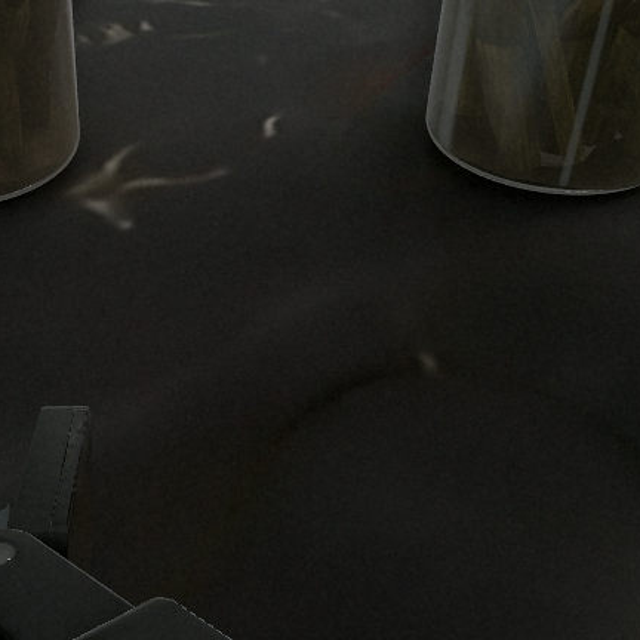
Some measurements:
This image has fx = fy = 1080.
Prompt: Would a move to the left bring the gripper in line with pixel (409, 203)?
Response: No.

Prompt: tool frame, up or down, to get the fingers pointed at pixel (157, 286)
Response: Down.

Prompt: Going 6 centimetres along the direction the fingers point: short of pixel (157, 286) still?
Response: Yes.

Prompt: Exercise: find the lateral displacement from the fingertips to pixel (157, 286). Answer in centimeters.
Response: Left 3.5 centimetres.

